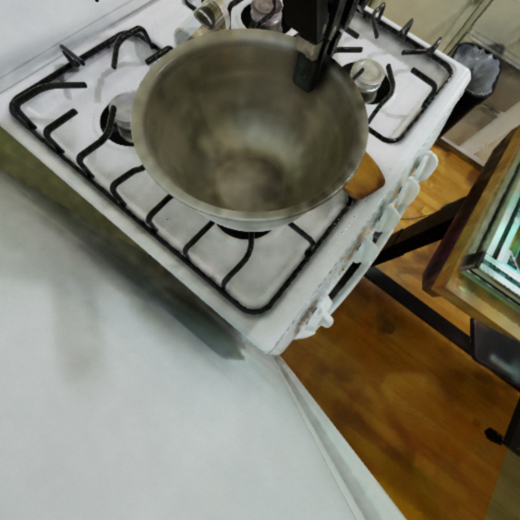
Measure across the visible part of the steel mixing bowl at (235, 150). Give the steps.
Physical span ~ 17.7 cm
Opposite edges: (151, 66), (347, 184)
Span in pixels = sqrt((347 - 151)**2 + (184 - 66)**2) = 229 px
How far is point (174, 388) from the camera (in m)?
0.141
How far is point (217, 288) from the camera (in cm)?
24.7
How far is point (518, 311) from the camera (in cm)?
40.5
